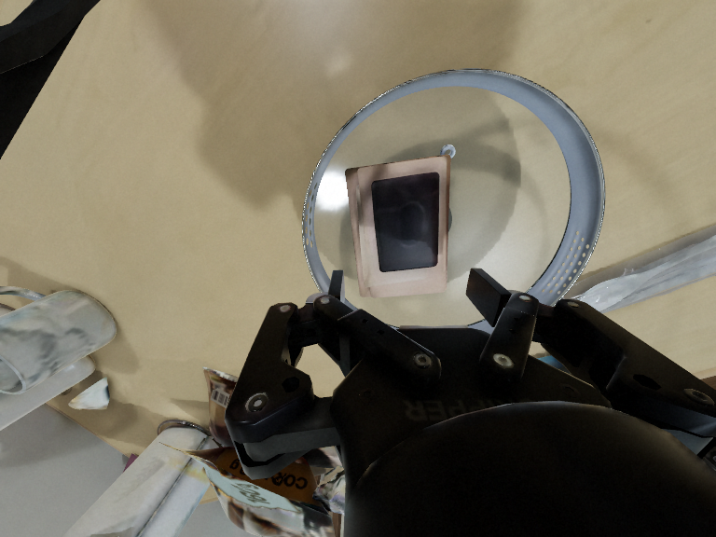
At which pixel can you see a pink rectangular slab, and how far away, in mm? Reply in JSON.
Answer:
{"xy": [409, 255], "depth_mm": 190}

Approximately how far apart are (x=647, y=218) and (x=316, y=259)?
11.94 inches

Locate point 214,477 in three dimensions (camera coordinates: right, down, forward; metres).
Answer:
(-0.221, 0.323, 0.352)

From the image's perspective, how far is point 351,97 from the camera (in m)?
0.201

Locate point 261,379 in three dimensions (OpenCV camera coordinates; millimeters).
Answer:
(-30, 35, 71)

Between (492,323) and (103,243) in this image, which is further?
(103,243)

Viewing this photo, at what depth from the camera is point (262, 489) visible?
0.329 m

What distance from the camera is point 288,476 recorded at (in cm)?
35.4

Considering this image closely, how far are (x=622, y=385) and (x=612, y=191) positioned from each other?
224 mm

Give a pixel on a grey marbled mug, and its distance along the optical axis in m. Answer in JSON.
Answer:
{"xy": [52, 341], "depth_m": 0.296}

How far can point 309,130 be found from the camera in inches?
8.52

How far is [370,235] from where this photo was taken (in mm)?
188

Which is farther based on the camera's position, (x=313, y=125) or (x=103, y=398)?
(x=103, y=398)

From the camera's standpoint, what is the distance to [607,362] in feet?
0.300

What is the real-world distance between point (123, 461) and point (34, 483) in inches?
5.19

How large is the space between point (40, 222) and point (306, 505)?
1.720 feet

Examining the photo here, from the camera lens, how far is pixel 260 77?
204 millimetres

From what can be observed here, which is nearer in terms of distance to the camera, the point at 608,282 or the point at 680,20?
the point at 680,20

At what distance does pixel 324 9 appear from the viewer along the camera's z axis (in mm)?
180
